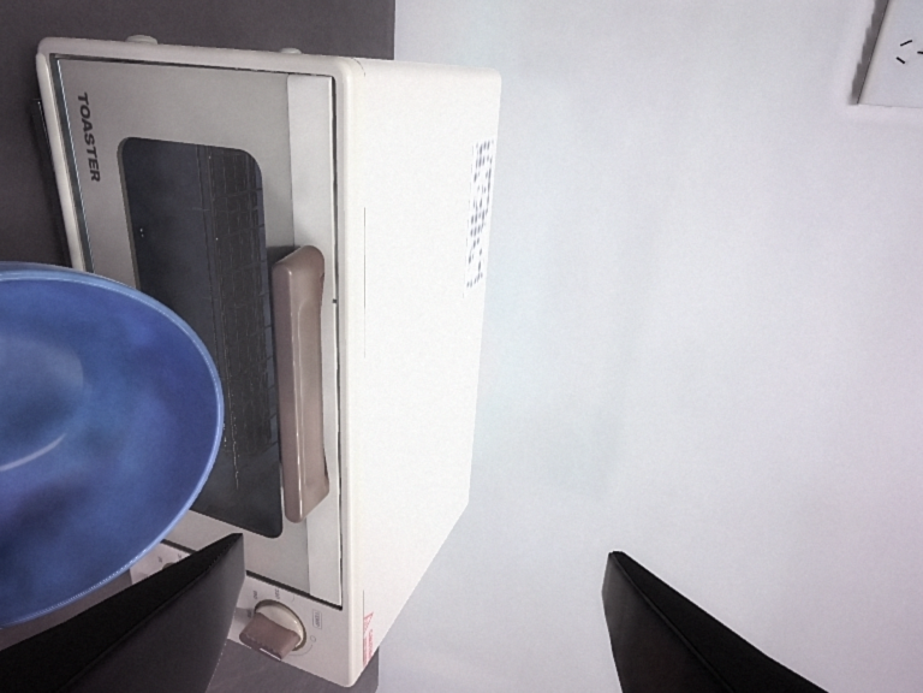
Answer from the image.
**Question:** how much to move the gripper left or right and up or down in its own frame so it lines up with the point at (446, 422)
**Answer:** 0.1 in to the left, then 3.8 in down

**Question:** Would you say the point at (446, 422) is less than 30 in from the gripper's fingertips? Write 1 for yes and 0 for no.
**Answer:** 1

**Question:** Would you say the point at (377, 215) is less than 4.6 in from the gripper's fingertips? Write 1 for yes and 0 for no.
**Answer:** 0

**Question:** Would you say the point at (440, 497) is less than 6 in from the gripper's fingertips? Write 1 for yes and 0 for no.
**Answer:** 0

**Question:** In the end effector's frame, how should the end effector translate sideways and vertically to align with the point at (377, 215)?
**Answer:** 1.2 in to the left, then 2.2 in up

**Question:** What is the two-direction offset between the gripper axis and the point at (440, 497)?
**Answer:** 0.2 in to the left, then 6.2 in down

